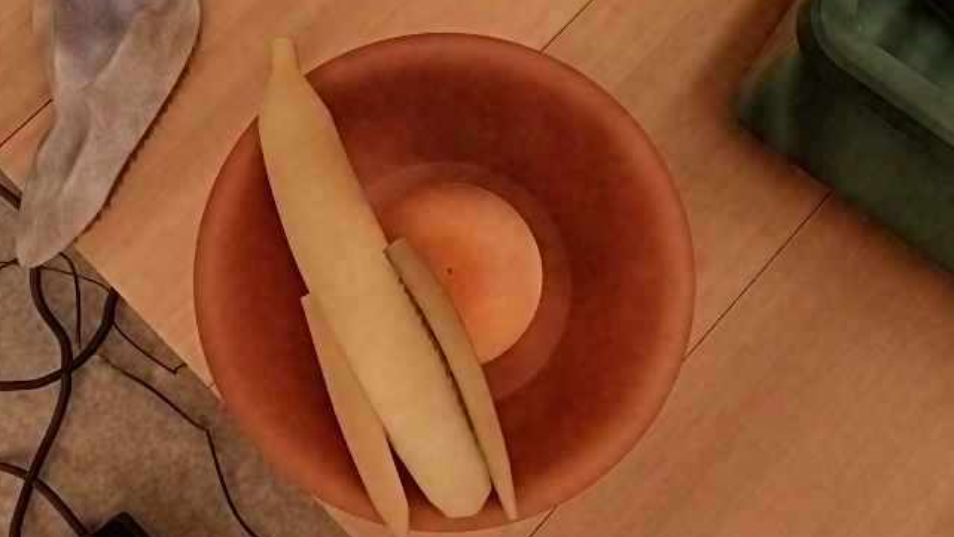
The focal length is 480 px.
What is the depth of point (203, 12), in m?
0.234
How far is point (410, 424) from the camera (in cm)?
13.4
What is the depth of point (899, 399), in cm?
22.1
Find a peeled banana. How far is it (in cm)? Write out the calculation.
Location: (307, 164)
Edge pixels: (291, 40), (450, 517)
Apparent size = √((450 - 291)² + (517 - 40)²) = 503 px
Physical size ≈ 15.4 cm
Distance from the camera = focal length · physical size / apparent size = 480 · 15.4 / 503 = 14.7 cm
